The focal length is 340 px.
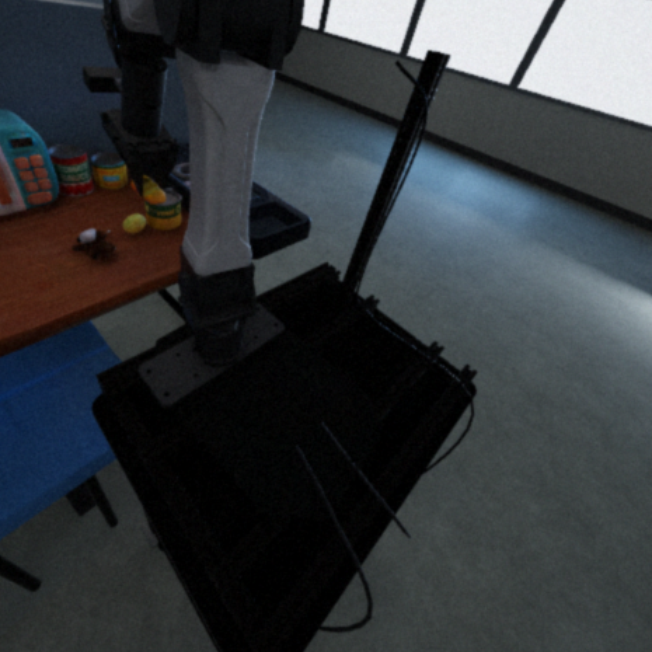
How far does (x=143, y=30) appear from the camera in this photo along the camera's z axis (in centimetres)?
31.3

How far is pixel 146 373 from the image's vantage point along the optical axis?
0.40 m

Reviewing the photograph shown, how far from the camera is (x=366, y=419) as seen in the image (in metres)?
0.46

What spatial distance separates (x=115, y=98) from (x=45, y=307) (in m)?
0.52

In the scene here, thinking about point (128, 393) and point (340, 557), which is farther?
point (128, 393)

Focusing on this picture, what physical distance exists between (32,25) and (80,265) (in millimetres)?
436

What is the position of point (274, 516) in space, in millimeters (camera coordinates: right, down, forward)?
(-59, 185, 359)

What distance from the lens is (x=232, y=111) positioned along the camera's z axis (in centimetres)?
23.3

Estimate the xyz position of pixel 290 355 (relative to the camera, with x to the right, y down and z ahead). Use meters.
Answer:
(-0.059, 0.038, 0.494)

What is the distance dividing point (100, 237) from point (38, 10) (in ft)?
1.34

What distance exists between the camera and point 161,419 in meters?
0.44

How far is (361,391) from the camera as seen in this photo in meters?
0.49

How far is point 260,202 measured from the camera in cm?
69.0

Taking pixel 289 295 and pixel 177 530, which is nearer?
pixel 177 530

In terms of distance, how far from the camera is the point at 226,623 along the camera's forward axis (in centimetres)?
34.6

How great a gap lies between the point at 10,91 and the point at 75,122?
0.373 feet

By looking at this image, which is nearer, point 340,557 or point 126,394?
point 340,557

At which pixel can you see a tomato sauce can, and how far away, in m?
(72, 180), 0.583 m
